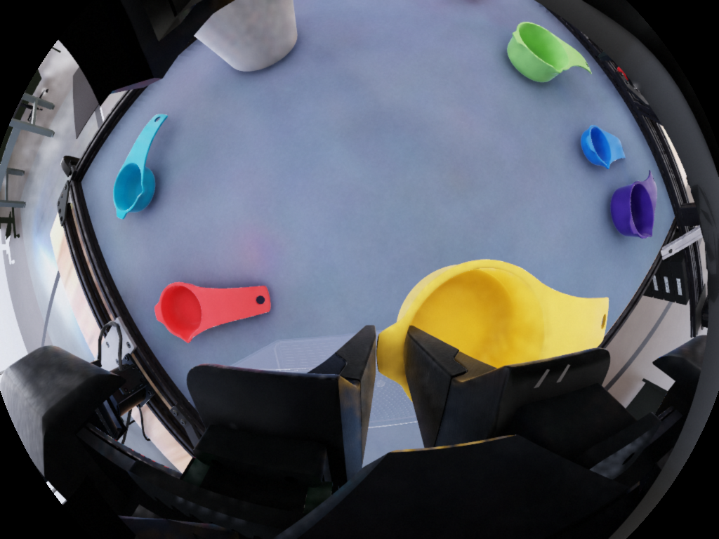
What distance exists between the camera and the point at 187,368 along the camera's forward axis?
0.882ft

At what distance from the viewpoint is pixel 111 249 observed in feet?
0.854

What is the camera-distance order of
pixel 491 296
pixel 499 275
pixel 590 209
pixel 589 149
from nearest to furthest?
pixel 499 275
pixel 491 296
pixel 589 149
pixel 590 209

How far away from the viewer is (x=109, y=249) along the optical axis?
0.261 m

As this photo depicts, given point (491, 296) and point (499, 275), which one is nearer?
point (499, 275)

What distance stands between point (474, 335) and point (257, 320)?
21.4 centimetres

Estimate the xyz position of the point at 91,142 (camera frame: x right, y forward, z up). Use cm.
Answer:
(-44.2, 22.8, 21.0)

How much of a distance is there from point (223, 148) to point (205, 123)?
5.2 cm

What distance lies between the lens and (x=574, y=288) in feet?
0.804

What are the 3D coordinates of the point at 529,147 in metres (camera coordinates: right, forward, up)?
(0.196, 0.234, 0.140)

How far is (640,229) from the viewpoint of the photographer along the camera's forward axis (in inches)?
8.26

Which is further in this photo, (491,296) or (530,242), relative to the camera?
(530,242)

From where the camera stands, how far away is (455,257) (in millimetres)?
248

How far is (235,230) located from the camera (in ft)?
0.827

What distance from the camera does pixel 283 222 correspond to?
25.0cm

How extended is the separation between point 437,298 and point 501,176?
0.629 feet

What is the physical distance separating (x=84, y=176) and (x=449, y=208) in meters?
0.581

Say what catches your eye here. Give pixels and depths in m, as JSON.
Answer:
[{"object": "green measuring cup", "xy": [549, 50], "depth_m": 0.194}, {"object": "blue measuring cup", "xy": [595, 144], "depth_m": 0.223}, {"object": "red measuring cup", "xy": [210, 311], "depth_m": 0.234}, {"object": "teal measuring cup", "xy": [134, 175], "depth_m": 0.240}, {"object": "purple measuring cup", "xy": [628, 200], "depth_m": 0.192}]
